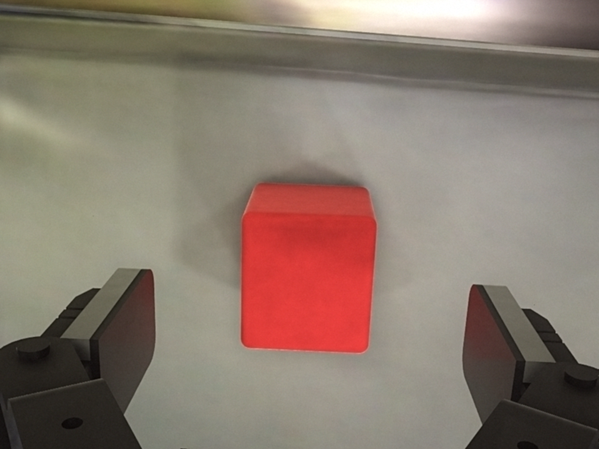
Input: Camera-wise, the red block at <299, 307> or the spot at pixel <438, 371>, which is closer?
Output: The red block at <299, 307>.
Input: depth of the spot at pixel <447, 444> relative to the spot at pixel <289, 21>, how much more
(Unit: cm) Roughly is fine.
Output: 4 centimeters.
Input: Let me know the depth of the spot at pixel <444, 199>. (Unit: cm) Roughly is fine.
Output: 22 centimeters.
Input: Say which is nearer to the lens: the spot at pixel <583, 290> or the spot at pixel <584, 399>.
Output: The spot at pixel <584, 399>.
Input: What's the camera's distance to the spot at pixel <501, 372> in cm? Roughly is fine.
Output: 12 centimeters.
